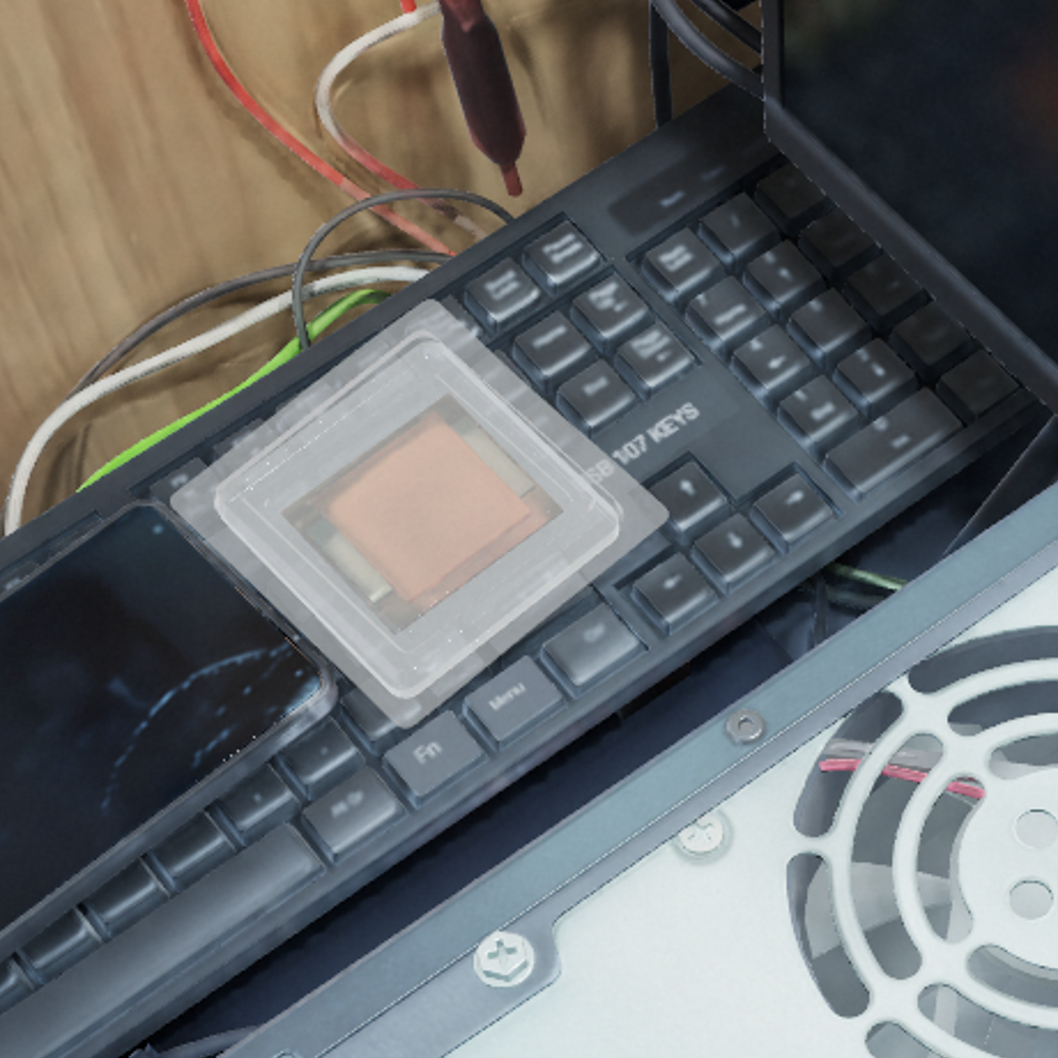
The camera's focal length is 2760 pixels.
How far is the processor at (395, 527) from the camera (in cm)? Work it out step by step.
Physical size ≈ 8.5 cm
Edges: (286, 616), (547, 404)
Size in pixels = √((547 − 286)² + (616 − 404)²) = 336 px
Distance from the camera = focal length × physical size ÷ size in pixels = 2760 × 8.5 ÷ 336 = 69.8 cm
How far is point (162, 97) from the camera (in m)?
0.68
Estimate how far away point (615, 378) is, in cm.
70.9
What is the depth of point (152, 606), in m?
0.67
